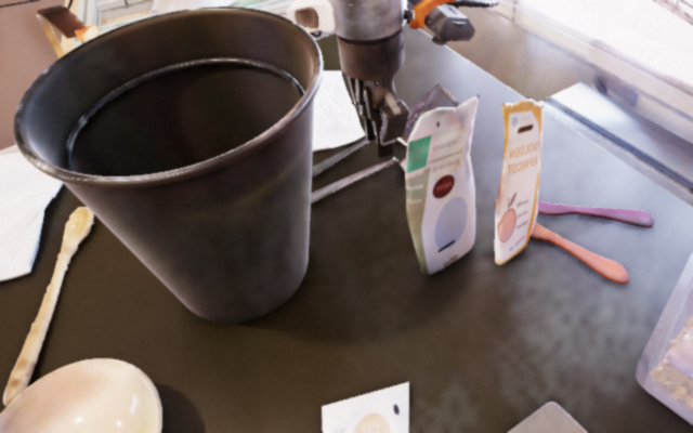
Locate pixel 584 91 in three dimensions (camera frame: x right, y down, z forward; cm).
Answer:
(59.3, -31.2, 139.5)

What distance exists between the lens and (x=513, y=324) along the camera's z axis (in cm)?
60.1

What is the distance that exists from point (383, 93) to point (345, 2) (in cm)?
11.6

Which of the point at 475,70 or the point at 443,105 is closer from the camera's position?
the point at 443,105

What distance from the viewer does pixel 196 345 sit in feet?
2.050

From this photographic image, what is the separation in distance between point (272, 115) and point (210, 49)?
0.320 feet

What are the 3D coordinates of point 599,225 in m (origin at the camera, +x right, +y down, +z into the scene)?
(0.309, 0.011, 0.683)

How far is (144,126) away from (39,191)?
297mm

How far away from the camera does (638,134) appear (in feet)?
4.132

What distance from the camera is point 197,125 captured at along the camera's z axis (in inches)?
26.24

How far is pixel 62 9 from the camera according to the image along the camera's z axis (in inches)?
41.67

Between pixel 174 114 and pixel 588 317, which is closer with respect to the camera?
pixel 588 317

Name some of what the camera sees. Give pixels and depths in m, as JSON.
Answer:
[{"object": "pouch", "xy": [440, 163], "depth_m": 0.564}, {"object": "wooden spoon", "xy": [39, 329], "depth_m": 0.653}, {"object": "black bin", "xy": [146, 131], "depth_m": 0.638}, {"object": "purple knife", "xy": [593, 211], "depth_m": 0.693}, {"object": "orange knife", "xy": [603, 263], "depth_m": 0.637}]

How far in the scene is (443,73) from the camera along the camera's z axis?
3.128ft

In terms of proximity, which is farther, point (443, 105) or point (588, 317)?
point (443, 105)

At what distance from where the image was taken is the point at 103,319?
66.4 cm

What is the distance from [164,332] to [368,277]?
245 mm

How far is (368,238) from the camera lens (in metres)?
0.709
